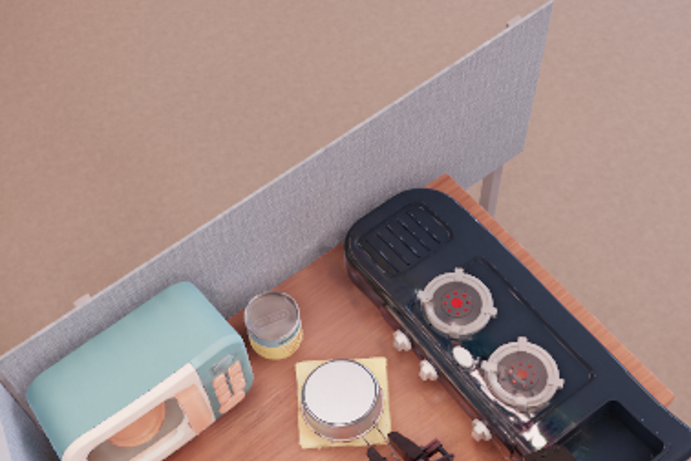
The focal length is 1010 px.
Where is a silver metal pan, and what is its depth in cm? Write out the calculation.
Pixel: (340, 401)
Opposite edges: (301, 397), (383, 404)
Span in pixels = sqrt((383 - 301)**2 + (404 - 397)**2) = 82 px
Actual span ~ 9.3 cm
Distance = focal length * actual span / span in pixels = 1010 * 9.3 / 82 = 114.5 cm
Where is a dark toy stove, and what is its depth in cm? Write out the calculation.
Pixel: (430, 244)
Opposite edges: (457, 403), (561, 303)
Span in pixels = sqrt((561 - 457)**2 + (403 - 303)**2) = 144 px
Actual span ~ 16.8 cm
Distance = focal length * actual span / span in pixels = 1010 * 16.8 / 144 = 117.8 cm
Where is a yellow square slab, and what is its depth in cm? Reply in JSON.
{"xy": [384, 421], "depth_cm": 116.1}
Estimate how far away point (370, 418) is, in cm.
113.4
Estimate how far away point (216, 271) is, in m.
1.179
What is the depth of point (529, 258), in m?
1.251
